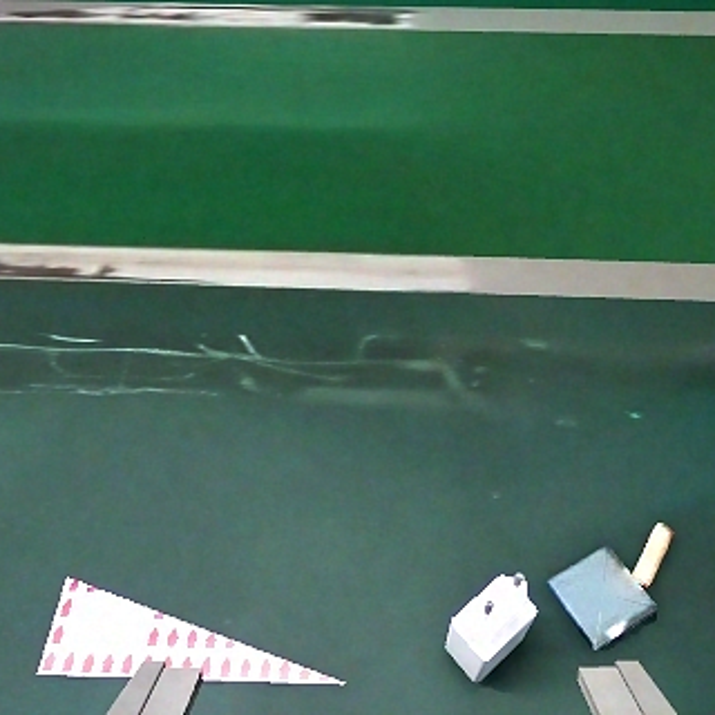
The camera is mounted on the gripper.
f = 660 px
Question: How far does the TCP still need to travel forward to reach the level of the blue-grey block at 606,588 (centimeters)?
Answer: Approximately 20.7 cm.

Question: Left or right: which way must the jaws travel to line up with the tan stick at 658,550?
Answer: Right.

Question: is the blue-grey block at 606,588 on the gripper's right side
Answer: Yes.

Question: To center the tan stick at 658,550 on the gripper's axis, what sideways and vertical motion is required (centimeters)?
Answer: Right 15.8 cm and down 8.5 cm.

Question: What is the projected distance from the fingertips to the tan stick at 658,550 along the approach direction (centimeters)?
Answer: Approximately 22.5 cm.

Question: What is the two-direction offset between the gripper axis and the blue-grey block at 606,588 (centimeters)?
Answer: Right 12.3 cm and down 9.8 cm.

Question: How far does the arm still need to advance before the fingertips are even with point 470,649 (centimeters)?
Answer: Approximately 15.6 cm.

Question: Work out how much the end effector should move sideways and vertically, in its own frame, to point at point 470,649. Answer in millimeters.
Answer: Right 41 mm and down 100 mm.

